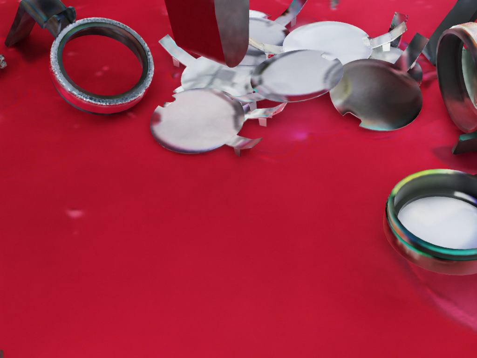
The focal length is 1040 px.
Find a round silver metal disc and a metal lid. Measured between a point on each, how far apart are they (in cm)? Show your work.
Round silver metal disc: pixel (199, 129), depth ≈ 65.5 cm
Metal lid: pixel (399, 98), depth ≈ 66.9 cm
Offset across the image ≈ 13.0 cm
Depth offset = 66.9 − 65.5 = 1.4 cm
Total distance = √(offset across the image² + depth offset²) = √(13.0² + 1.4²) = 13.1 cm
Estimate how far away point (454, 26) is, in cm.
62.8
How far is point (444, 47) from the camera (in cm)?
64.8
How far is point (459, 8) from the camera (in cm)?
69.3
